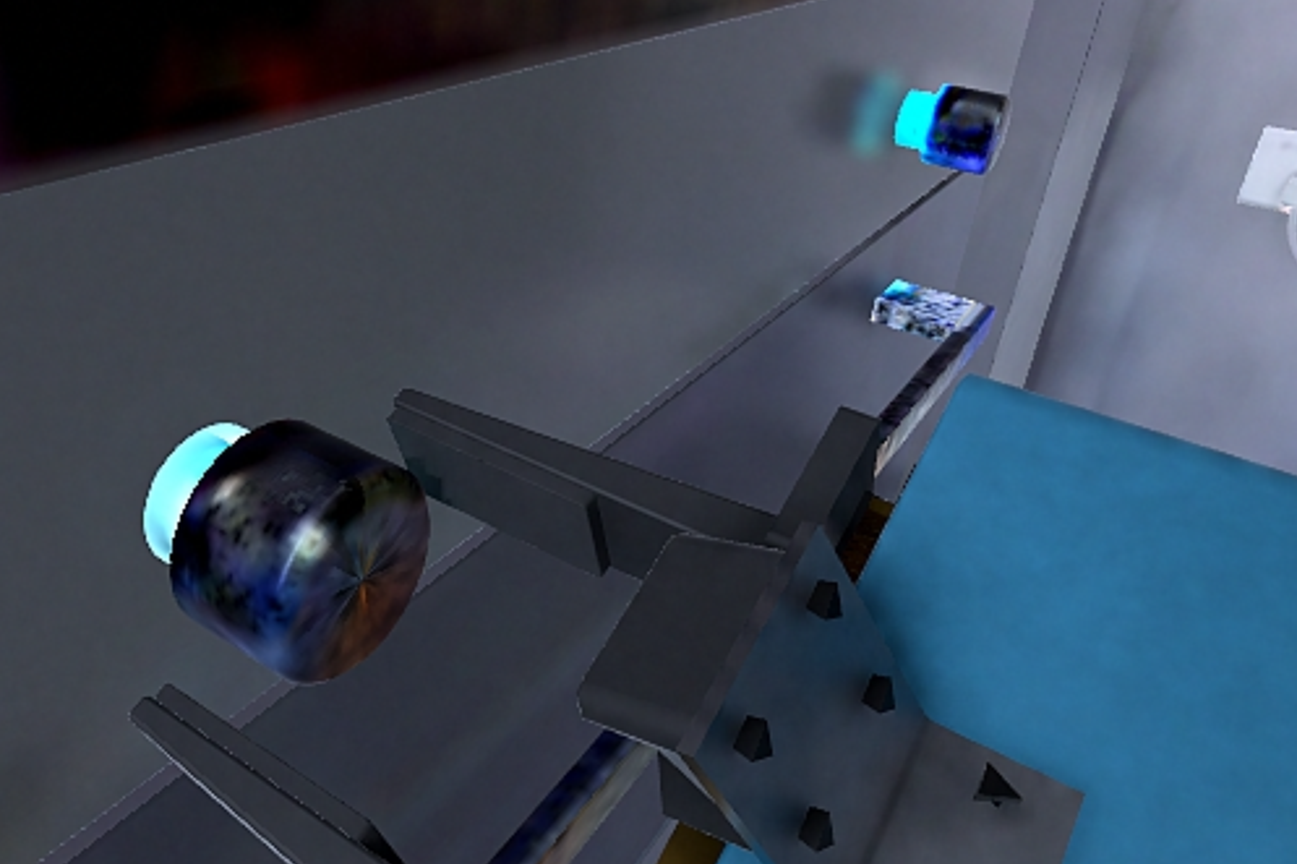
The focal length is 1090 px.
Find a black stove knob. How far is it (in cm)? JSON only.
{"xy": [238, 533], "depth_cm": 17.1}
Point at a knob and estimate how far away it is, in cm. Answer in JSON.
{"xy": [948, 116], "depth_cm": 48.7}
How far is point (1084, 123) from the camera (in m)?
1.111
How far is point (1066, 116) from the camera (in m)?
0.990
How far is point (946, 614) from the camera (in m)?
0.135
